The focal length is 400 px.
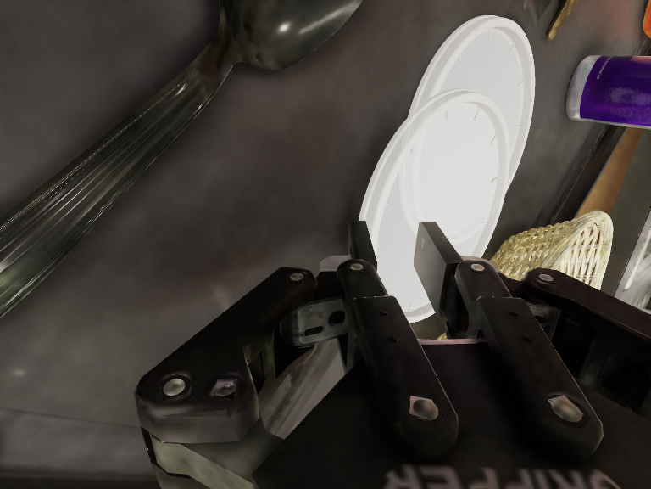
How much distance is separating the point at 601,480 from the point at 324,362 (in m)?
0.144

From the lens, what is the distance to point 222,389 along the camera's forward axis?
8.0 centimetres

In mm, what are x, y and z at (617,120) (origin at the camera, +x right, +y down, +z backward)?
(204, -87, -280)

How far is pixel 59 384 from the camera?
0.373 ft

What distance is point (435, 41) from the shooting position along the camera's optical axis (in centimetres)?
17.4

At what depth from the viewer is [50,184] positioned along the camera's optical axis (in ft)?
0.285

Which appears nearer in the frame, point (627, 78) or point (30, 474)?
point (30, 474)

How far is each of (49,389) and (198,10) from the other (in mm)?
111

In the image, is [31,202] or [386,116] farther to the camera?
[386,116]

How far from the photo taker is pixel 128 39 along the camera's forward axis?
97 mm

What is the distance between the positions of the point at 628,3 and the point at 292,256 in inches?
14.12

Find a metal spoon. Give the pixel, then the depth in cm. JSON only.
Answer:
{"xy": [28, 253], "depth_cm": 8.9}

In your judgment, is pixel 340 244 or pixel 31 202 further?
pixel 340 244

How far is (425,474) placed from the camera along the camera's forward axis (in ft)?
0.213

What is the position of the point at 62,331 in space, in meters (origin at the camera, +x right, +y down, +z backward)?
(-0.072, 0.024, -0.109)

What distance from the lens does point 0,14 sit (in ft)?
0.264

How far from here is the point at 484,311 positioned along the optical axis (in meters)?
0.097

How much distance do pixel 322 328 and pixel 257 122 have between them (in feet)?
0.223
